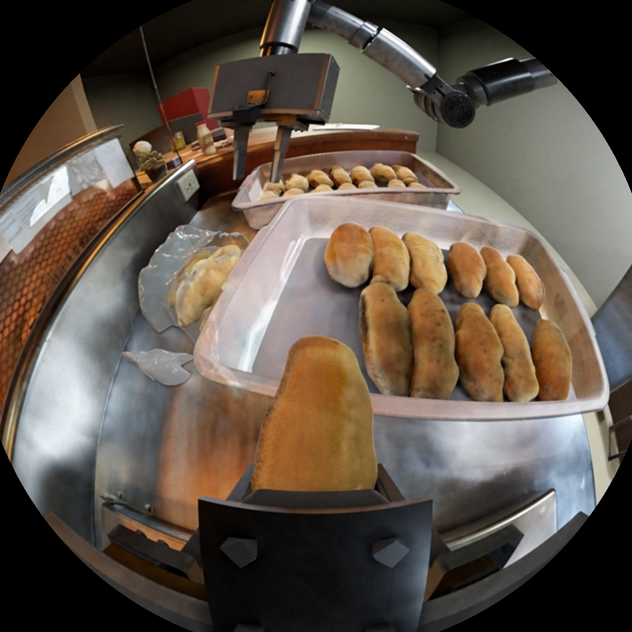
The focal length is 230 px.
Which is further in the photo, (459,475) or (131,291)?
(131,291)

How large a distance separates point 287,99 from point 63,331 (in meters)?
0.44

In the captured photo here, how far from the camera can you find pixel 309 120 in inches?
8.03

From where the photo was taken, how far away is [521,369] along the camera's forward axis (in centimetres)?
19.5

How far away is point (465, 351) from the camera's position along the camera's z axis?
22.4cm

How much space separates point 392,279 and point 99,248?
0.51 m

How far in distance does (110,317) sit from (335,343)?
17.08 inches

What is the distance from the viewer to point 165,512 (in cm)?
17.0

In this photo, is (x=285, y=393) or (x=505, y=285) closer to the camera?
(x=285, y=393)

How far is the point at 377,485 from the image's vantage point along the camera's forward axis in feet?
0.27

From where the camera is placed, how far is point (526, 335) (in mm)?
251

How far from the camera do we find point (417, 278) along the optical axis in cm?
30.9

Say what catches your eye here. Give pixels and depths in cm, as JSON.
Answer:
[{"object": "golden bread roll", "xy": [386, 340], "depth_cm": 23.9}]

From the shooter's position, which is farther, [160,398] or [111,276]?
[111,276]

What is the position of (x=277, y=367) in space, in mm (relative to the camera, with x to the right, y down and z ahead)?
(-47, 64, 280)

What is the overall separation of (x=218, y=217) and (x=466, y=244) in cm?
60.1

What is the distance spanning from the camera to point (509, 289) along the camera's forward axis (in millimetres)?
266

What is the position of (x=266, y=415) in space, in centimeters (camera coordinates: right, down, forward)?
(-2.3, 4.6, 10.0)
